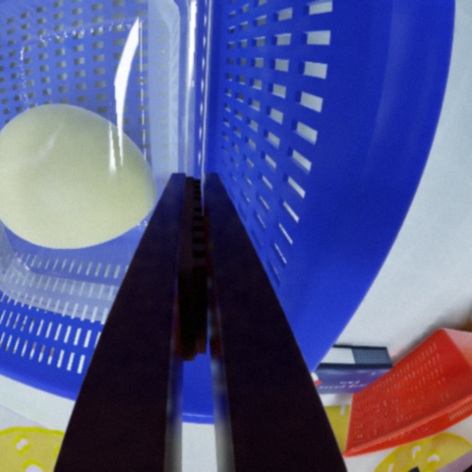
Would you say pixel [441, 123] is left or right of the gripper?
Right

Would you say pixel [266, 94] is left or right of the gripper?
Right

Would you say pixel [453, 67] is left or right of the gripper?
Right

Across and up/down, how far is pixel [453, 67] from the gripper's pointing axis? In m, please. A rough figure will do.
Right by 0.16 m, then up by 0.08 m

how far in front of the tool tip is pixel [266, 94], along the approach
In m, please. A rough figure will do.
0.01 m

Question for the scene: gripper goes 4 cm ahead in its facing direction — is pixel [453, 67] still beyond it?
Yep

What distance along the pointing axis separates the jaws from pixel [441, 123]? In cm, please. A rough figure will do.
6 cm

